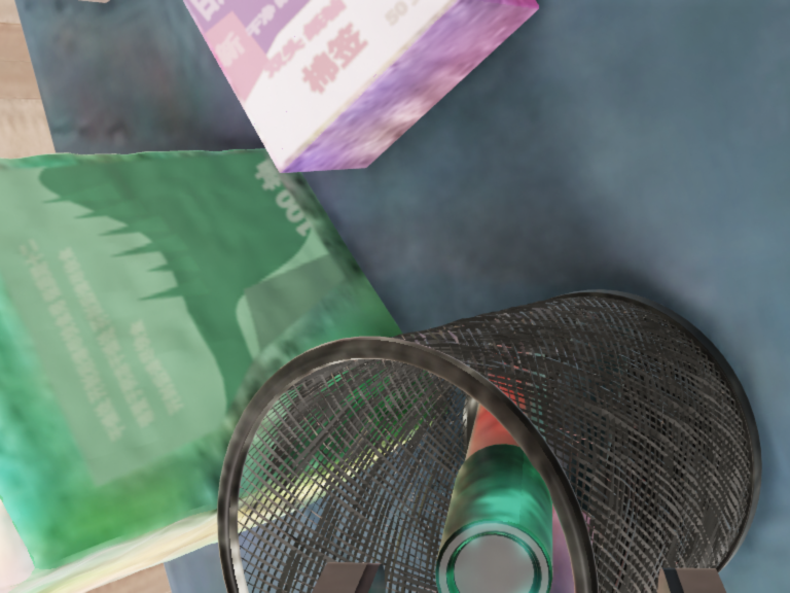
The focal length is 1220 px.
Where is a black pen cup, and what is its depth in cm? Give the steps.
Location: (672, 402)
Edge pixels: (229, 441), (759, 441)
Span in pixels = 759 − 229 = 530 px
Real span ≈ 12.0 cm
Depth = focal length × real span ÷ span in pixels = 1220 × 12.0 ÷ 530 = 27.6 cm
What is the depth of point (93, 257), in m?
0.272
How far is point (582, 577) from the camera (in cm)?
20.4
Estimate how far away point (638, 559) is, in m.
0.225
